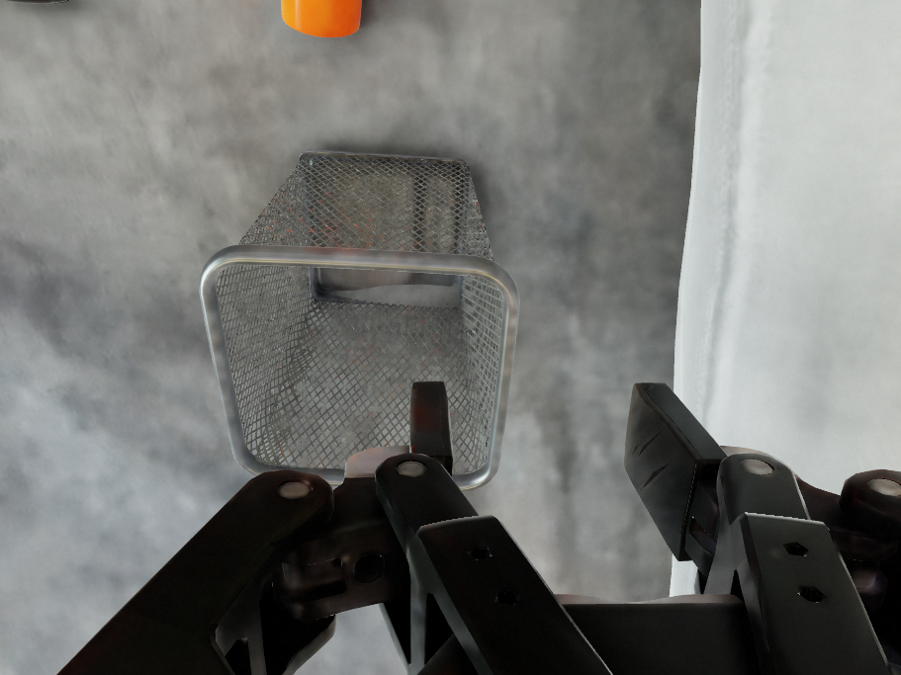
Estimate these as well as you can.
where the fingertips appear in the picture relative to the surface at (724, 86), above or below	Below.
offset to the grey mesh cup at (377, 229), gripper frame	Left: 40 millimeters, up: 8 millimeters, forward: 176 millimeters.
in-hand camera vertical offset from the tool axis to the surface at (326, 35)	Up: 83 millimeters.
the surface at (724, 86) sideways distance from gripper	Right: 47 millimeters.
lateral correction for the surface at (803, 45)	Right.
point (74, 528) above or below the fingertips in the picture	Below.
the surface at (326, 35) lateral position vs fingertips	Left: 54 millimeters.
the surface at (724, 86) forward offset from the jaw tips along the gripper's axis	36 millimeters.
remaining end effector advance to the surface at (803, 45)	9 millimeters.
